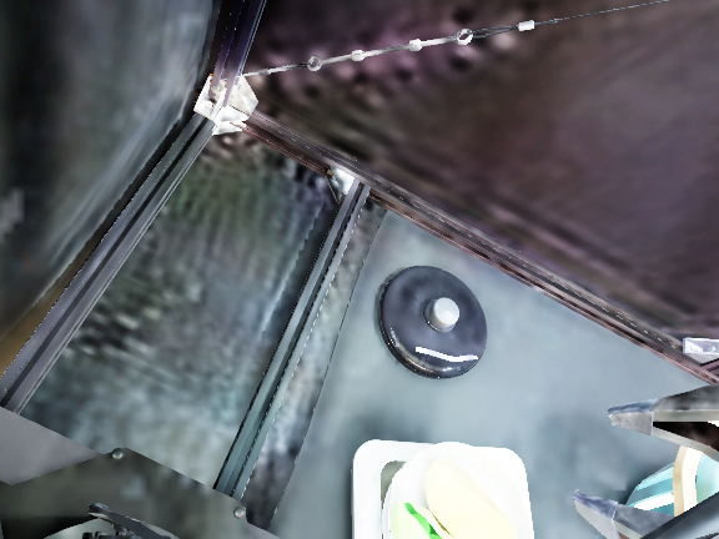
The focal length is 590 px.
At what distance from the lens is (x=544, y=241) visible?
610 millimetres

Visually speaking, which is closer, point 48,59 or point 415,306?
point 48,59

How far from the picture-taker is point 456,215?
2.061 feet

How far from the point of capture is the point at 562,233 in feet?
1.95

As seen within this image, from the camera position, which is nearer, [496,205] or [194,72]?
[194,72]

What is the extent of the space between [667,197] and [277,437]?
0.39 m

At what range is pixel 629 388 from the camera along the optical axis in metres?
0.62

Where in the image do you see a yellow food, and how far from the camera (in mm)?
(467, 507), 424 mm

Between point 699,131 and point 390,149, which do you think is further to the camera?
point 390,149

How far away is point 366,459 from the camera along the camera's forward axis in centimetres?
45.0

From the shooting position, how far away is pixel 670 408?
1.233 ft

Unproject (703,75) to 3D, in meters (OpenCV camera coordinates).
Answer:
(0.243, -0.137, 0.424)

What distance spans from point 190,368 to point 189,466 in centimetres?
7.4

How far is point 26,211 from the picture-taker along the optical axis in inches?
12.88

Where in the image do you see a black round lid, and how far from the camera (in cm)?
(438, 321), 53.9 cm

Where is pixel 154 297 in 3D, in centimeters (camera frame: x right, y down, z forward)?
(-16.7, 2.3, 47.8)

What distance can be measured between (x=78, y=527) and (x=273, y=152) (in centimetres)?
38.5

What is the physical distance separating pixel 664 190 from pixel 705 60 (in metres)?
0.13

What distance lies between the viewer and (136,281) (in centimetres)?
47.8
